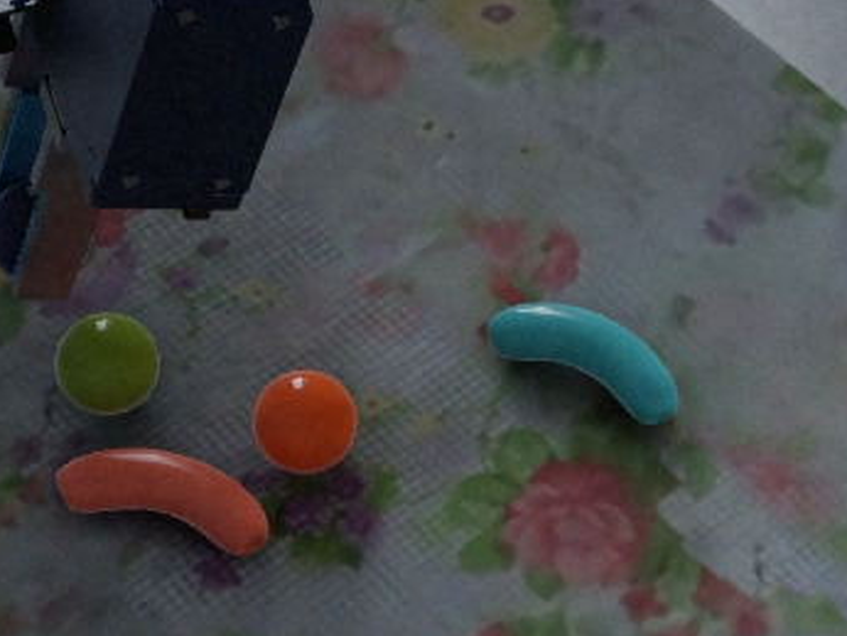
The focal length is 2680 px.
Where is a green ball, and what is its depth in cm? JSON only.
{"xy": [106, 367], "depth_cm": 84.9}
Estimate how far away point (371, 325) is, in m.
0.90
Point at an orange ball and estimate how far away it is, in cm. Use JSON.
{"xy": [305, 408], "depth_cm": 84.0}
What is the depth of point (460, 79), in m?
0.97
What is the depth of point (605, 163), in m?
0.95
